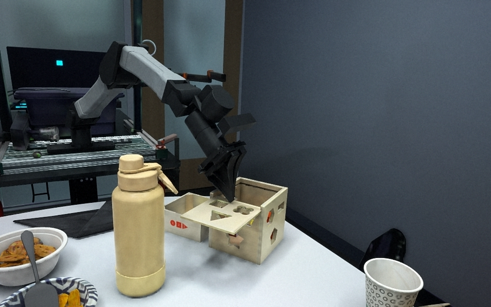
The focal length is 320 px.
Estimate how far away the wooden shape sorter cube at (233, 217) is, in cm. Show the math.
True size ~ 19.4 cm
Endpoints: (222, 251), (248, 179)
Size in the image = sqrt((248 - 222)**2 + (251 - 179)**2) = 77 px
Distance = focal length * true size / size in the image = 320 * 19.4 / 77 = 80.6 cm
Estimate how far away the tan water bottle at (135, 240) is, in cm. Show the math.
True size ~ 8.7 cm
Endpoints: (114, 241), (164, 239)
Size in the image = sqrt((164 - 114)**2 + (241 - 239)**2) = 50 px
Distance = focal length * true size / size in the image = 320 * 8.7 / 50 = 55.7 cm
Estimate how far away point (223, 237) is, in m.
0.752
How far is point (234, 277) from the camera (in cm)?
67.2
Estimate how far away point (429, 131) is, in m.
1.591
